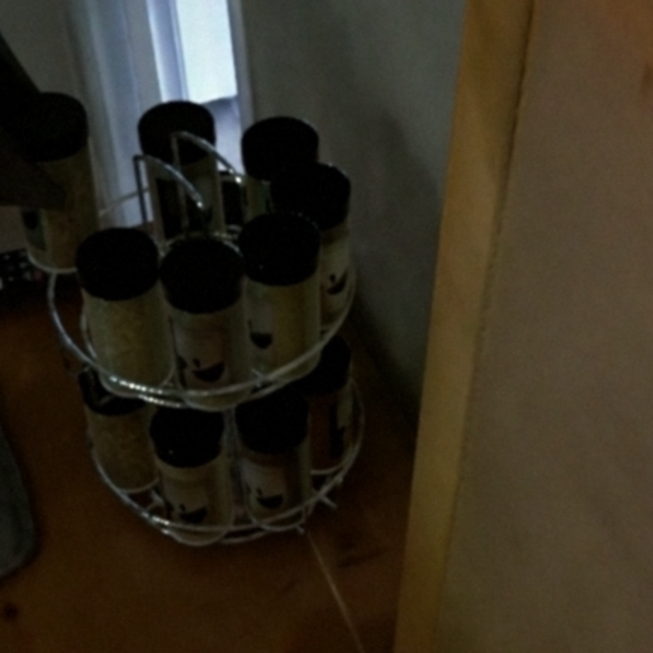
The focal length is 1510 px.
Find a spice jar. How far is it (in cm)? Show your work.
Pixel: (41, 229)
Edge pixels: (19, 213), (97, 202)
Apparent size = √((97 - 19)² + (213 - 202)²) = 79 px
Actual size ≈ 4.2 cm
Distance = focal length · actual size / apparent size = 1510 · 4.2 / 79 = 80.3 cm
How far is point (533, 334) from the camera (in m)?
0.543
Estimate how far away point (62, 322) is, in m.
1.103
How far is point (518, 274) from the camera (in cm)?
54.3
